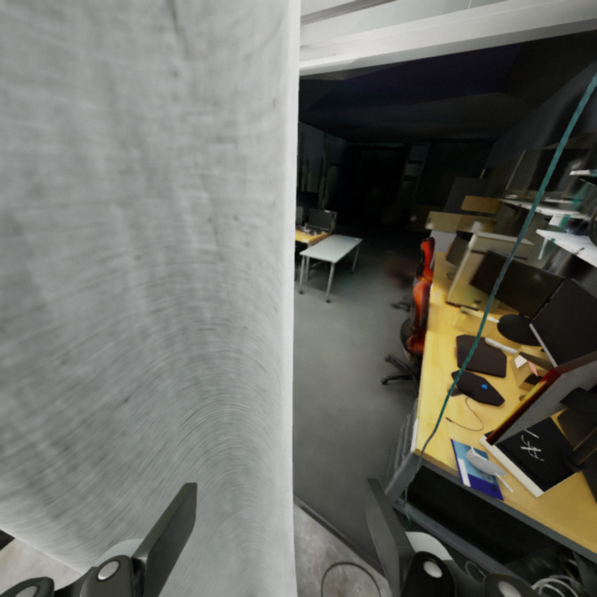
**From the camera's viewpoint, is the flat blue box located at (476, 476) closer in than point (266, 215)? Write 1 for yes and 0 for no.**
0

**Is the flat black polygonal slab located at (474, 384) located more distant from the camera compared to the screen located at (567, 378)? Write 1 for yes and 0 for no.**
1

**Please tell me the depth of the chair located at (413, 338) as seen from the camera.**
about 183.2 cm

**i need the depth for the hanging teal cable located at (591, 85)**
about 27.6 cm

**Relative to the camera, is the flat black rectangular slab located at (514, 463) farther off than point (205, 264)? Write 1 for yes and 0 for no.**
1

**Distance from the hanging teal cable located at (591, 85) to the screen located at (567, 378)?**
about 74.5 cm

